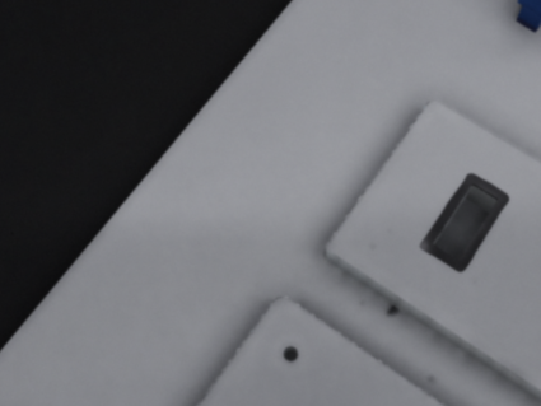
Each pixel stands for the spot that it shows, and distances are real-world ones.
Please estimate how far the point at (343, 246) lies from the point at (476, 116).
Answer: ~55 mm
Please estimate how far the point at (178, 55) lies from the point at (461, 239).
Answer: ~95 mm
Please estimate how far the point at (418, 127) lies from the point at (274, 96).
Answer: ~41 mm
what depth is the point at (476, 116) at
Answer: ~222 mm
